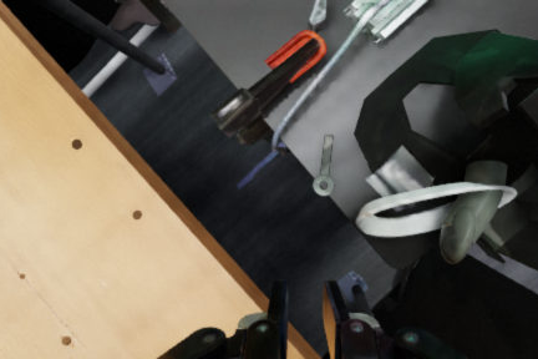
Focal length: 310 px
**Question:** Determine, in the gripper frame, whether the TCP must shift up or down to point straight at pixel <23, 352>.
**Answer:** Down.

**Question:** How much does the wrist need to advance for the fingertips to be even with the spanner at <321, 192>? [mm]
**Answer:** 117mm.

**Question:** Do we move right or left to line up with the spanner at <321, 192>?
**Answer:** Right.

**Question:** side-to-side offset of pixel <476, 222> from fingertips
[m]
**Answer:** 0.127m right.

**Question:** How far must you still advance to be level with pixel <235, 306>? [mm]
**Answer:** 97mm.

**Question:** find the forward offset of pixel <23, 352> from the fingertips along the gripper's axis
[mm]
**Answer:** 104mm.

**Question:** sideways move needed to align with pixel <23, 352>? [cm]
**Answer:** 25.0cm left.

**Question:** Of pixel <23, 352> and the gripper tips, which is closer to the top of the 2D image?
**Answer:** The gripper tips.

